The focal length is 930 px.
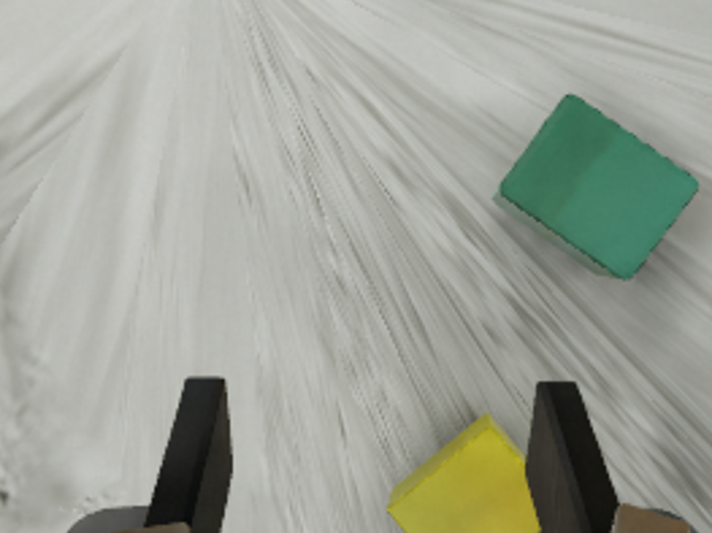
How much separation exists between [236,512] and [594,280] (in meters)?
0.121

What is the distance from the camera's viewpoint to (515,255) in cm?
25.9

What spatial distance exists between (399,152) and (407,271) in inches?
1.32

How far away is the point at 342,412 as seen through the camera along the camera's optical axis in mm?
265

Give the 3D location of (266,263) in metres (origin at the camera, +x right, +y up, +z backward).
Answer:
(-0.026, 0.001, -0.266)

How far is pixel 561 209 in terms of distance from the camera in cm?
21.6

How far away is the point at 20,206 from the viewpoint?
0.273 m

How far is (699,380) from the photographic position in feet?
0.836

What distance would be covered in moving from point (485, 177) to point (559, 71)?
3.5 centimetres

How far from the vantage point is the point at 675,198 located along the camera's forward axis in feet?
0.700

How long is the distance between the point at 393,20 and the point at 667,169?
0.295ft

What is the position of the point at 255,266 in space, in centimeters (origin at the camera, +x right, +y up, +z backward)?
(-2.9, 0.0, -26.6)

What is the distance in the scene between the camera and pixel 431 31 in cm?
26.0

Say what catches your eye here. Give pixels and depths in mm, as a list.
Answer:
- green block (586,174): 215 mm
- yellow block (480,501): 240 mm

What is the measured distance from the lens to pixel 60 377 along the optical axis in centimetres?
27.3
